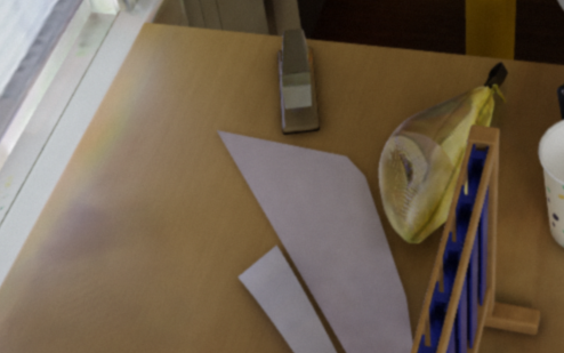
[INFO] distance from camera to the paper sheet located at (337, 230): 1.143m
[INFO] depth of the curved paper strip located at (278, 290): 1.087m
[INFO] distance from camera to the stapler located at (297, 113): 1.249m
